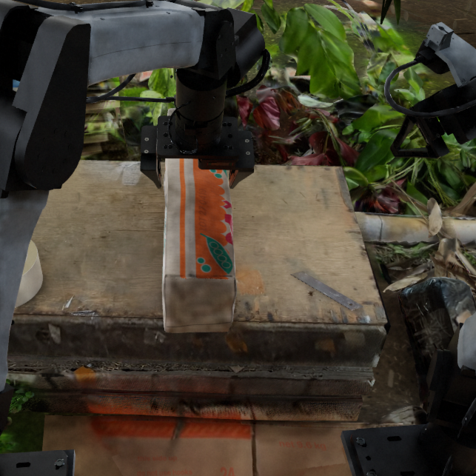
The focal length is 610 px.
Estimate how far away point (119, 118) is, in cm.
157.5
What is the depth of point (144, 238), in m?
0.917
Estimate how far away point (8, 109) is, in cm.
44.6
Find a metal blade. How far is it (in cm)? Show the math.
Pixel: (339, 298)
Edge pixels: (296, 273), (357, 308)
Span in the image = √((357 - 296)² + (308 - 273)²) = 70 px
Physical span ≈ 9.9 cm
Distance from the camera = focal length · physical span / span in the image = 610 · 9.9 / 70 = 86.3 cm
